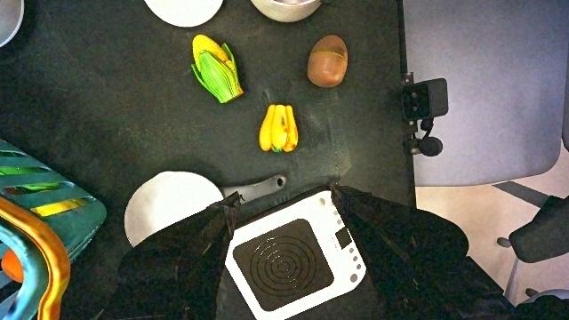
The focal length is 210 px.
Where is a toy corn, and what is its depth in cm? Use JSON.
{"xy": [223, 75], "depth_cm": 24.1}
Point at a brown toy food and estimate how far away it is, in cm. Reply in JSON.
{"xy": [324, 74], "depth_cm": 24.7}
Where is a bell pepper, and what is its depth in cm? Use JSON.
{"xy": [278, 122], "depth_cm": 25.4}
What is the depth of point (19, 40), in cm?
25.6
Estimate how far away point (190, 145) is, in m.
0.29
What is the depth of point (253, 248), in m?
0.29
